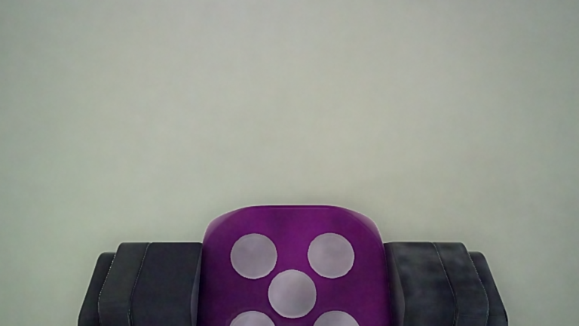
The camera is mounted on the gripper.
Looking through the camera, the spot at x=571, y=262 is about 14 centimetres away.
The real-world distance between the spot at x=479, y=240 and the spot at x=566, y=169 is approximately 4 centimetres.
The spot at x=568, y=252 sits 14 centimetres from the camera.
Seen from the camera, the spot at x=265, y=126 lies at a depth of 17 centimetres.
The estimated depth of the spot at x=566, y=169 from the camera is 15 centimetres.
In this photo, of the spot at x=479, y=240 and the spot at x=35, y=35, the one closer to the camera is the spot at x=479, y=240.
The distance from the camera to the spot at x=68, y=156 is 17 centimetres.
